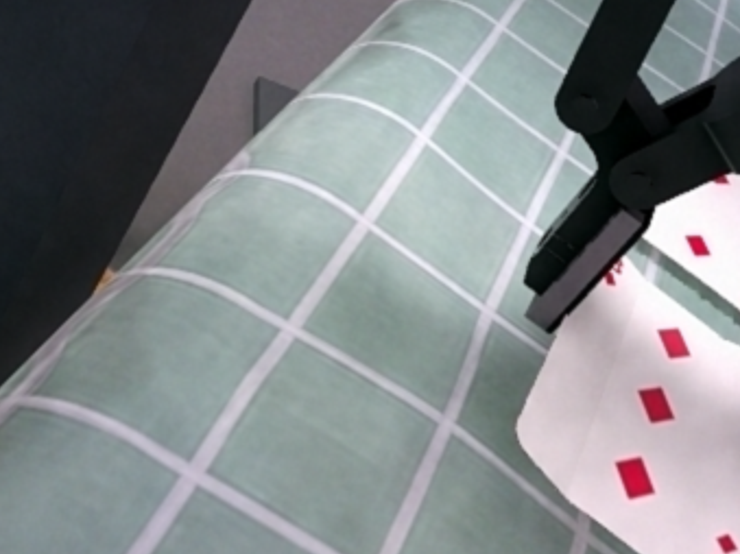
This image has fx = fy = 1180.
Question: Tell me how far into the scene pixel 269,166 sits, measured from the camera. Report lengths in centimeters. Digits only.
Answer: 29.4

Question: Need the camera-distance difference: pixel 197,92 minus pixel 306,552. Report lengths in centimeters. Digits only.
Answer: 45.8

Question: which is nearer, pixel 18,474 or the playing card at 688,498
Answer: pixel 18,474

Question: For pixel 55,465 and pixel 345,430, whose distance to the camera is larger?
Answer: pixel 345,430

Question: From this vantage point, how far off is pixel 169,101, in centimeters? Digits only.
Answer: 62.8

